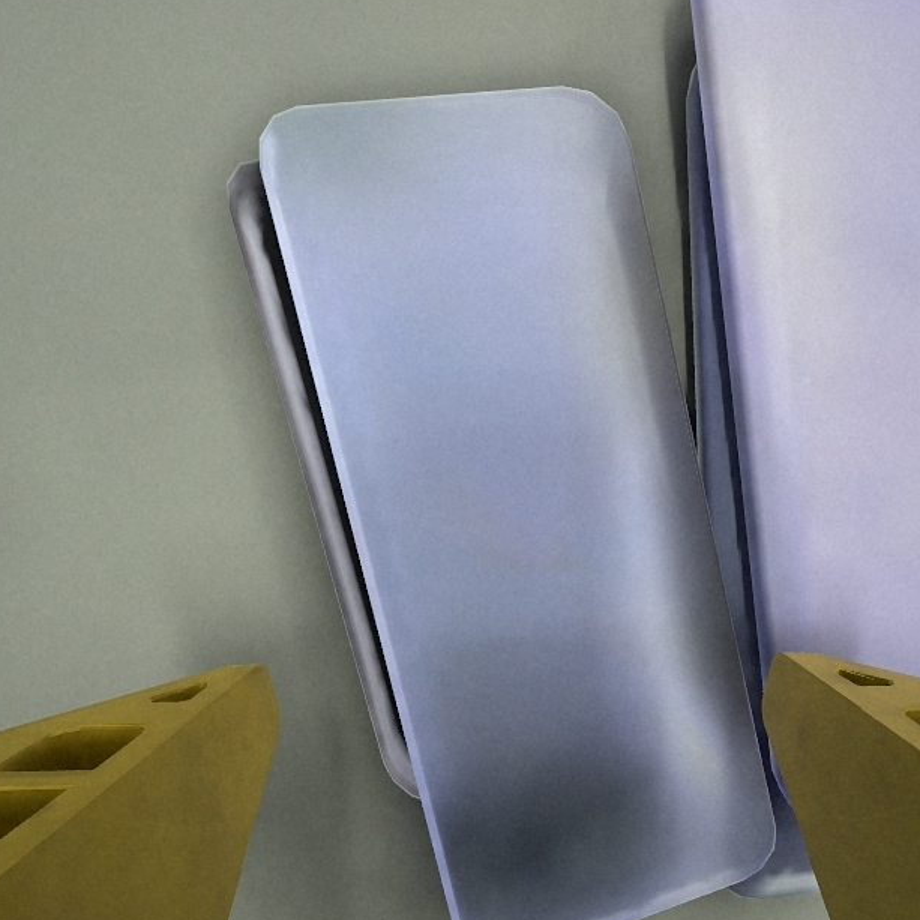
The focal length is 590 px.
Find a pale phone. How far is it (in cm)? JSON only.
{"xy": [490, 315], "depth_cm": 10.2}
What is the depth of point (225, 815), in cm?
8.1
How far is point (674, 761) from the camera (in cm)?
11.7
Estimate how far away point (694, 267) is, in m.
0.112
